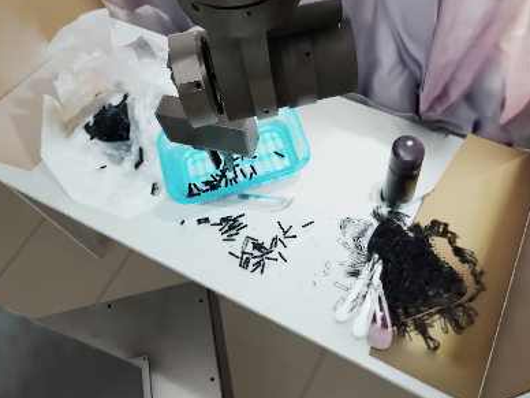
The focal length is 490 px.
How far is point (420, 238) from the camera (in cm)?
89.1
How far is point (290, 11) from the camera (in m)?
0.316
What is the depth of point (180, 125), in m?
0.841
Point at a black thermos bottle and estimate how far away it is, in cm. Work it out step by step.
Position in the image: (396, 185)
Endpoints: (385, 182), (415, 190)
Apparent size = sqrt((415 - 385)^2 + (190 - 182)^2) = 31 px
Real size ≈ 5.6 cm
Depth = focal length * real size / apparent size = 490 * 5.6 / 31 = 88.5 cm
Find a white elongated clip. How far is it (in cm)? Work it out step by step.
Position in the image: (364, 319)
Endpoints: (356, 336), (381, 261)
Apparent size = sqrt((381 - 356)^2 + (336 - 261)^2) = 79 px
Real size ≈ 14.9 cm
Depth = focal length * real size / apparent size = 490 * 14.9 / 79 = 92.4 cm
